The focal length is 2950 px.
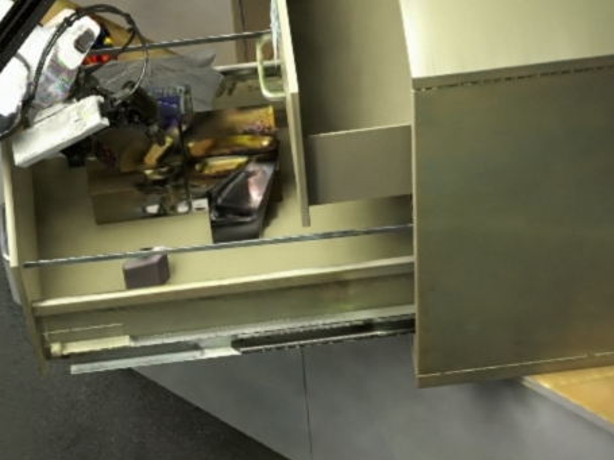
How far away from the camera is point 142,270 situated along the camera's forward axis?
12.609 feet

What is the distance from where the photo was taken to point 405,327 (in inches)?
152.06

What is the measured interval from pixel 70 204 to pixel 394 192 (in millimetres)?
575

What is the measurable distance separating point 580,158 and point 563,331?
435 mm

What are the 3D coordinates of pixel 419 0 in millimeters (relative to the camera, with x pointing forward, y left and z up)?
(3366, -128, 262)

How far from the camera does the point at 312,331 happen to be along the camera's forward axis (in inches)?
151.30

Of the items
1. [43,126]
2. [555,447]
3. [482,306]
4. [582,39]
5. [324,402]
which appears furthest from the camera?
[324,402]

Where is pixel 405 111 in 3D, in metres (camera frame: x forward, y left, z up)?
(3.653, -0.122, 0.147)

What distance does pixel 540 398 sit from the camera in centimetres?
407.1

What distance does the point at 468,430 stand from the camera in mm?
4299

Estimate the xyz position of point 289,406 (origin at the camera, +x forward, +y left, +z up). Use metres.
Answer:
(4.630, 0.028, -0.278)

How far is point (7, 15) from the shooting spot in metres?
2.03

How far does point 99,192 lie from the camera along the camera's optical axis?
3886 millimetres

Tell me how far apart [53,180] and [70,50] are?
0.47 metres

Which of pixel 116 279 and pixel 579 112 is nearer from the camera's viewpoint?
pixel 579 112

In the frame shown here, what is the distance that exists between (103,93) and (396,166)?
37.6cm

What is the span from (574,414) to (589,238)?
0.45 m

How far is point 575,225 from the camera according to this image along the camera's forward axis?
3.65 metres

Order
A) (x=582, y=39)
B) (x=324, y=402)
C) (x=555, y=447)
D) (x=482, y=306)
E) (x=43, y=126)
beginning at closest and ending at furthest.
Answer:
(x=582, y=39)
(x=43, y=126)
(x=482, y=306)
(x=555, y=447)
(x=324, y=402)

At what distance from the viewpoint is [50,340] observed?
381.2 cm

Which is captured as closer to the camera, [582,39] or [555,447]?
[582,39]

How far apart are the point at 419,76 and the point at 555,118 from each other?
0.20 m
